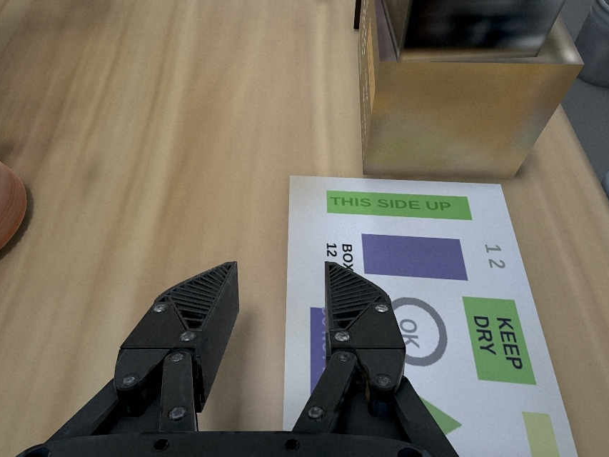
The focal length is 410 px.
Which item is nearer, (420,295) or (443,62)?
(443,62)

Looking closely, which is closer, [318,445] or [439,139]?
[318,445]

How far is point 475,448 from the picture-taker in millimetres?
197

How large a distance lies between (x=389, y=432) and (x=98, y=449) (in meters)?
0.070

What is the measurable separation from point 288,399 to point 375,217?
12.3 cm

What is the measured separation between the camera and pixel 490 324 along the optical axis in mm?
228

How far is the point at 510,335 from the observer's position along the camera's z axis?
0.737ft

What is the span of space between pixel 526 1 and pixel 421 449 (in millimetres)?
198

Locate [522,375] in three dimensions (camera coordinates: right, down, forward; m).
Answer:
(0.114, 0.077, 0.213)

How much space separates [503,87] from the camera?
0.727 ft

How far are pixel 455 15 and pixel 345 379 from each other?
170 mm

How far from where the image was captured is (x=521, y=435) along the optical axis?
0.199 meters

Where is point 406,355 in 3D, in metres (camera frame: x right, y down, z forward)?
(0.055, 0.068, 0.221)

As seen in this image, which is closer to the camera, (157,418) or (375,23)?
(157,418)

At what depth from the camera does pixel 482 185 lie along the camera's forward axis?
0.280m

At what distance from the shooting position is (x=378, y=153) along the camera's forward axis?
10.62 inches

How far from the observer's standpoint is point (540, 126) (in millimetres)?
243
